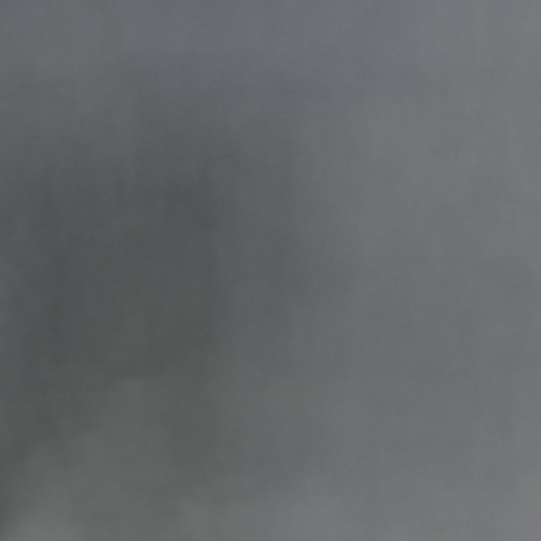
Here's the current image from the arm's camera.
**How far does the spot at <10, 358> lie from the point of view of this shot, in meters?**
Estimated at 0.065 m.

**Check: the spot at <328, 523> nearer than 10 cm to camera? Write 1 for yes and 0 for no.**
1

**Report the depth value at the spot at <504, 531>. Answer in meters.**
Depth: 0.071 m.

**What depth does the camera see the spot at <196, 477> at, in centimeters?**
Looks like 6.9 cm.

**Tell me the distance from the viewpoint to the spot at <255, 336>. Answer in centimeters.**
Its depth is about 5.6 cm.

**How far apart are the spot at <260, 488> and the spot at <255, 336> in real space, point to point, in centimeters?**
Just about 1.8 cm.

